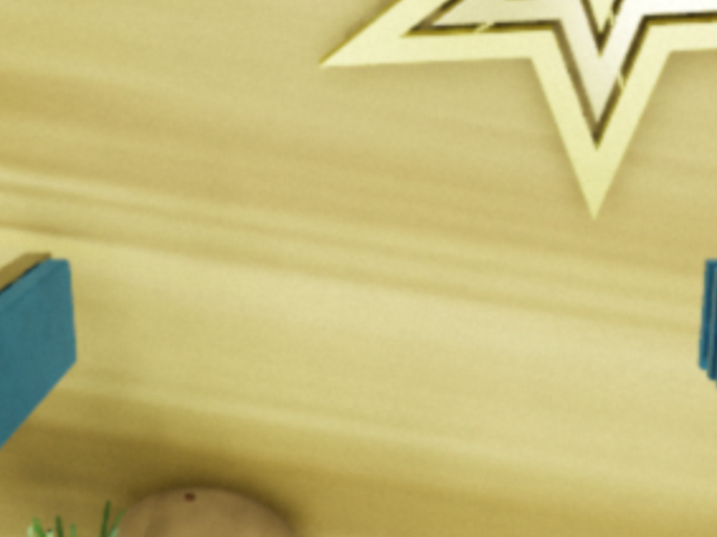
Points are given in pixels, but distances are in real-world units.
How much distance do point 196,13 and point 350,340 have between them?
116mm

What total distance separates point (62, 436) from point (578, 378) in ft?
0.597

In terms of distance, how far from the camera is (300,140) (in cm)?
27.0

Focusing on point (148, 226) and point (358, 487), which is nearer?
point (148, 226)

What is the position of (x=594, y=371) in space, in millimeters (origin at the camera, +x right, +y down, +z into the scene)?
(77, 33, 312)

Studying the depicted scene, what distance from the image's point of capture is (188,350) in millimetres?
320

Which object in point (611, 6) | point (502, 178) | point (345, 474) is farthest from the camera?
point (345, 474)

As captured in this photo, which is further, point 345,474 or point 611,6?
point 345,474

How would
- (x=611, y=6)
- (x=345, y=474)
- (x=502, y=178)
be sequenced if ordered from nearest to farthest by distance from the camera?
(x=611, y=6)
(x=502, y=178)
(x=345, y=474)

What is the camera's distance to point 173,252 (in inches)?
11.67

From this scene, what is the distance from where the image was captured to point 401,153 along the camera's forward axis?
27.0cm

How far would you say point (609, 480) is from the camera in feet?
1.119

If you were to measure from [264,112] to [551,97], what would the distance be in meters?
0.078

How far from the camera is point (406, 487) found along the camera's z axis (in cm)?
35.1

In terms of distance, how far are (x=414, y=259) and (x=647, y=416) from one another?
100 mm

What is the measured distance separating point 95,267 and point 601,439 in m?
0.177

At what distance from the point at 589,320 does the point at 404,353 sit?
60 millimetres

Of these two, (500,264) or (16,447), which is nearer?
(500,264)

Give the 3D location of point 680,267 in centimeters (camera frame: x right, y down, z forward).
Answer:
(9.6, 0.0, 28.6)

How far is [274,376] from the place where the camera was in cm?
32.4

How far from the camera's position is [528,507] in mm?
353

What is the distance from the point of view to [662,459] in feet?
1.093

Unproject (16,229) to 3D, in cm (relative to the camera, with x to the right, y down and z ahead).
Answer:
(-10.4, -1.2, 29.6)
